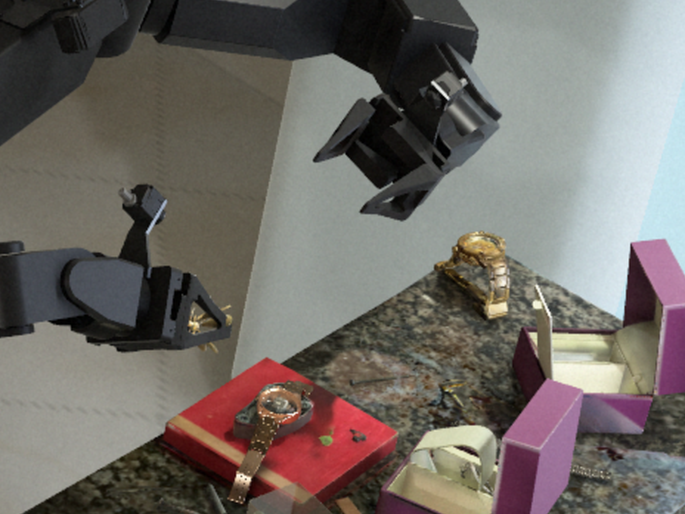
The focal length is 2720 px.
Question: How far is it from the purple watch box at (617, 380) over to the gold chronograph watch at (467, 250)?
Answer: 21 cm

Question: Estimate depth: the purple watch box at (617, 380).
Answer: 273 cm

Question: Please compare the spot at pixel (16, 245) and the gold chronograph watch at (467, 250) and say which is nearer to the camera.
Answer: the spot at pixel (16, 245)

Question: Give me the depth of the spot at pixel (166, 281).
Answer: 232 cm

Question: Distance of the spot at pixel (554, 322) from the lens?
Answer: 284 cm

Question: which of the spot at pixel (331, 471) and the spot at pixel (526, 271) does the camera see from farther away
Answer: the spot at pixel (526, 271)

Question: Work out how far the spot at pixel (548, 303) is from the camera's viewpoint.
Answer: 287 cm

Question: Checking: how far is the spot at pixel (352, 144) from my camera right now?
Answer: 266 cm

